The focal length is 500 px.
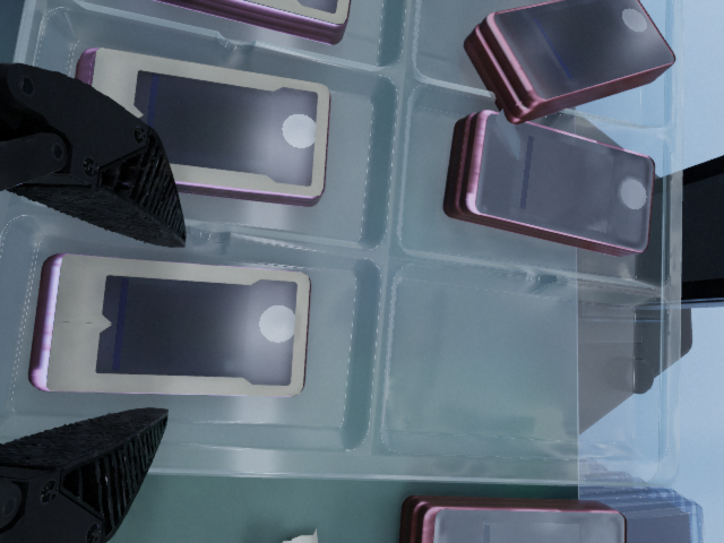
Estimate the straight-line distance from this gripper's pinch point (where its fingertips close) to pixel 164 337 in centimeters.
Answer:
0.6

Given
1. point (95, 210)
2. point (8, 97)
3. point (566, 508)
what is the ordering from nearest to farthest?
point (8, 97), point (95, 210), point (566, 508)

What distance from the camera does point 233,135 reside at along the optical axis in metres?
0.211

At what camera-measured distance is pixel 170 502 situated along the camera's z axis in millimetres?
208

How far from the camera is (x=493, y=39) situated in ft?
0.779

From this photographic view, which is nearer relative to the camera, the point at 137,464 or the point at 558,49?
the point at 137,464

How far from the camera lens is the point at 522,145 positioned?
24.4 centimetres

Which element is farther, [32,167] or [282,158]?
[282,158]

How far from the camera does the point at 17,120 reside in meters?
0.107

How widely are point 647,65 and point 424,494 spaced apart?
0.793 feet

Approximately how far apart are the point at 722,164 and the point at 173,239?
54.5 centimetres

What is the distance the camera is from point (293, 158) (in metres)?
0.216

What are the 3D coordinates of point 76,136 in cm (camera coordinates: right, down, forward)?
(-6.7, -3.2, 11.8)

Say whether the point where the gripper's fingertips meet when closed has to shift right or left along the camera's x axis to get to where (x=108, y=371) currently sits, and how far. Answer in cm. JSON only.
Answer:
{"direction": "left", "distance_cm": 2.3}

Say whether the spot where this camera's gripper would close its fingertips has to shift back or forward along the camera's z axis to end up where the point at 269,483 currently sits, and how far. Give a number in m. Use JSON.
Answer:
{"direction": "forward", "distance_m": 0.022}

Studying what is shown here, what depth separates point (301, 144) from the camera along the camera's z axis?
0.217m

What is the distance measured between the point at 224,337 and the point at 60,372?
0.060m

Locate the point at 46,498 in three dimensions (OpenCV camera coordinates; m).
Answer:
(-0.070, 0.051, 0.112)

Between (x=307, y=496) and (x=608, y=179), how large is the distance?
8.25 inches

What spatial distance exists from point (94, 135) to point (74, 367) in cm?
10.2

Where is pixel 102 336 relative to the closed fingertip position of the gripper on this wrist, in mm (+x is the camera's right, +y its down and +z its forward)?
(-26, 4, -3)

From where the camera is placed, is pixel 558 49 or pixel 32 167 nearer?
pixel 32 167

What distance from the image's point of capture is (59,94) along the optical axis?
112 millimetres

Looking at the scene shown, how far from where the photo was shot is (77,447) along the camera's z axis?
0.134 metres

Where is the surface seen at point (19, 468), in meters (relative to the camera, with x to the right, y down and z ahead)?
(-0.080, 0.046, 0.117)

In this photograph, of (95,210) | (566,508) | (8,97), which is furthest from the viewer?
(566,508)

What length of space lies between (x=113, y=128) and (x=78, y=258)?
0.081m
